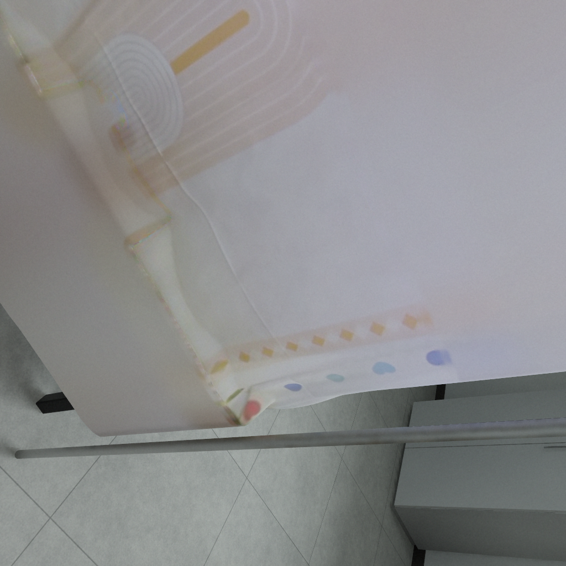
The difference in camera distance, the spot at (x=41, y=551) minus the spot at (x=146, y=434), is -0.4 m.
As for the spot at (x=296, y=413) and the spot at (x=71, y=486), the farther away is the spot at (x=296, y=413).
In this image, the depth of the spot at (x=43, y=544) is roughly 1.2 m.
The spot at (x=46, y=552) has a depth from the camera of 1.2 m.
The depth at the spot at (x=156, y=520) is 1.5 m.
